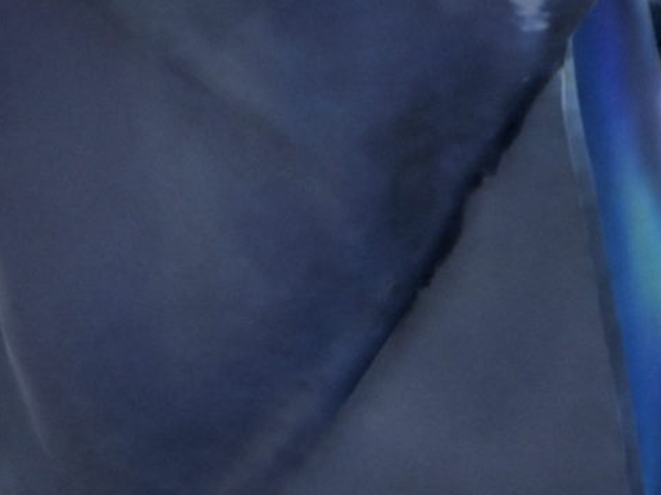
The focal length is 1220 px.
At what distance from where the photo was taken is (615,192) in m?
0.167

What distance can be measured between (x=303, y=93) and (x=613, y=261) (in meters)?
0.074

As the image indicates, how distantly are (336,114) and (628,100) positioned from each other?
0.226 ft

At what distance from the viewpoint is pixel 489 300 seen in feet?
0.379

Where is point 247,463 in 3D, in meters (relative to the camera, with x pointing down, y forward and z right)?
(0.023, 0.130, -0.009)

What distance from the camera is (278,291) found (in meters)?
0.117

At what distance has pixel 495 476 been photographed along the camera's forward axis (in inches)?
4.39

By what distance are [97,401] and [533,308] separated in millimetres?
48

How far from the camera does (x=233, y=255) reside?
117 millimetres

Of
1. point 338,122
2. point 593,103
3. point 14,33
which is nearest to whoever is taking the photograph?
point 338,122

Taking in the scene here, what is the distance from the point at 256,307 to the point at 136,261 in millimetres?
14

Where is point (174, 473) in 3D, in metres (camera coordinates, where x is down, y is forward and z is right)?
(0.025, 0.131, -0.017)

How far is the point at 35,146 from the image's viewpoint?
131mm

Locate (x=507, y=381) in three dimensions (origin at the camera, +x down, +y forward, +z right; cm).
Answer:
(1.2, 11.3, 1.6)

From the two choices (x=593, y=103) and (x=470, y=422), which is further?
(x=593, y=103)

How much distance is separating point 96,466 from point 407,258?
0.143 ft

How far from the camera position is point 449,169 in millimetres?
115

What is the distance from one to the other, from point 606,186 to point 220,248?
0.068 m

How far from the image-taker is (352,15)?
0.364 ft

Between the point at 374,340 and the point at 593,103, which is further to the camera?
the point at 593,103

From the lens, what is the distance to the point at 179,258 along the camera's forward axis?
0.121 m

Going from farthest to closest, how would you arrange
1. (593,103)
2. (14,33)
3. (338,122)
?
(593,103) → (14,33) → (338,122)
